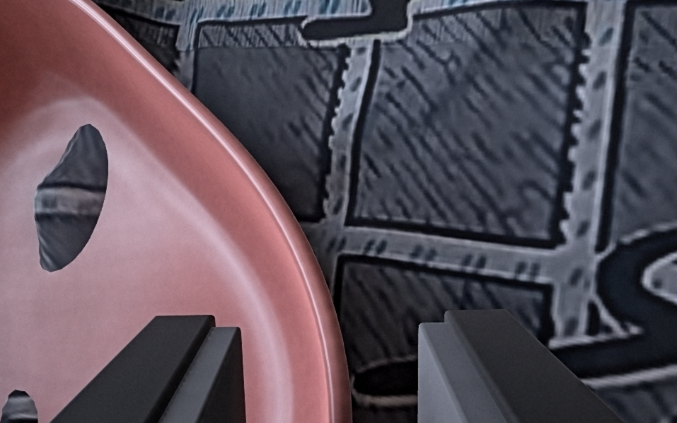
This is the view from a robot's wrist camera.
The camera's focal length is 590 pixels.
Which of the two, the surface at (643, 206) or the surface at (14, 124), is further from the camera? the surface at (14, 124)
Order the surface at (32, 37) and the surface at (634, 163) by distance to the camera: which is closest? the surface at (634, 163)
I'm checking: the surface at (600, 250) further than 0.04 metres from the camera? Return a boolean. true
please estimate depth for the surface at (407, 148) roughly 0.101 metres
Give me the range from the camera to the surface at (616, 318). roughly 0.085 metres
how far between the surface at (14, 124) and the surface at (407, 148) roughly 0.094 metres
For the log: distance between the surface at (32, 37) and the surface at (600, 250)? roughly 0.116 metres
